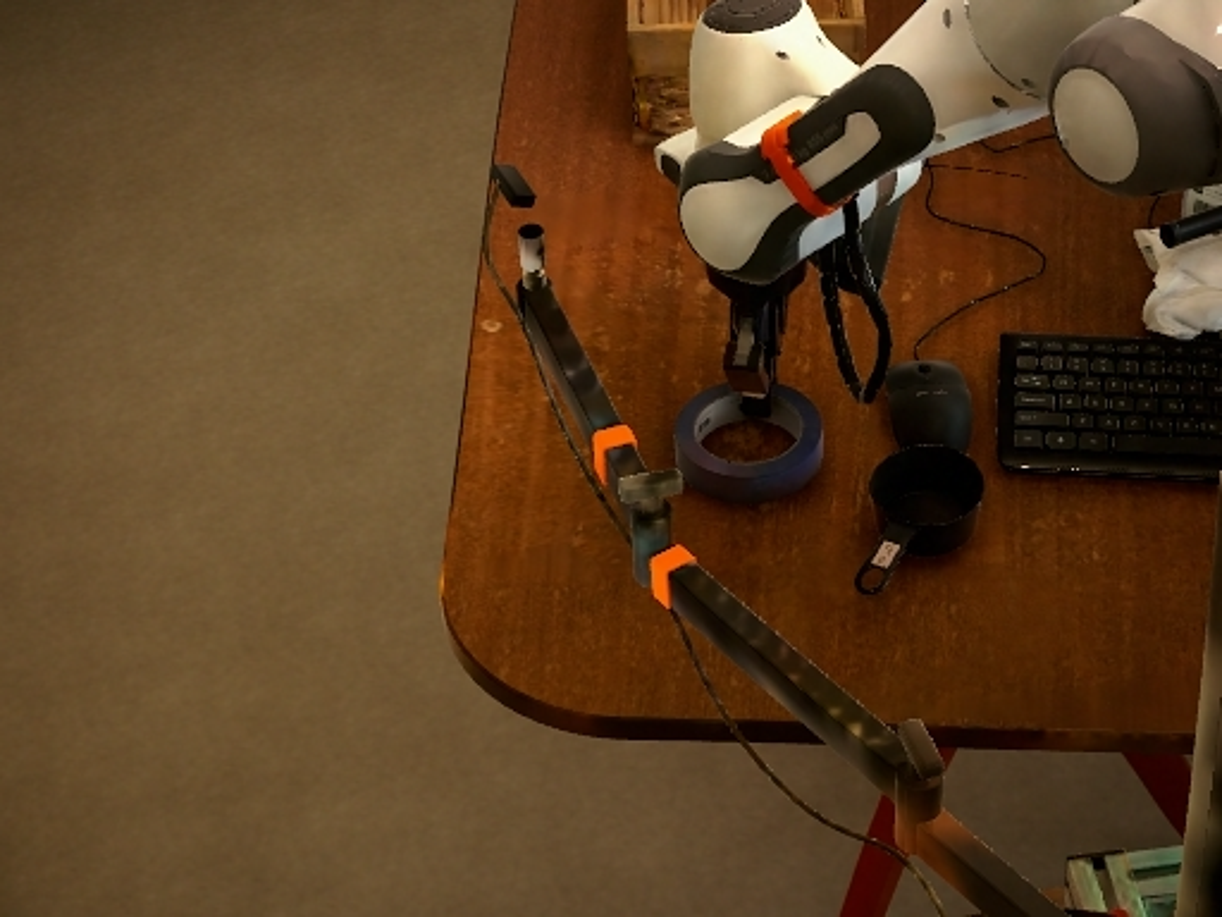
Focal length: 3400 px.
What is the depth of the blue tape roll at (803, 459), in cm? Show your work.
Actual size ≈ 10.8 cm
Edges: (676, 442), (823, 442)
Apparent size = 823 - 676 = 147 px
Distance = focal length × actual size / apparent size = 3400 × 10.8 / 147 = 249.8 cm
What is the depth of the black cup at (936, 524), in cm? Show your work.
Actual size ≈ 7.4 cm
Edges: (874, 515), (975, 530)
Apparent size = √((975 - 874)² + (530 - 515)²) = 102 px
Distance = focal length × actual size / apparent size = 3400 × 7.4 / 102 = 246.7 cm
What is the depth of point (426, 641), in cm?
346.1
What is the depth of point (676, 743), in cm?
334.6
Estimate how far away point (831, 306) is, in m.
2.347
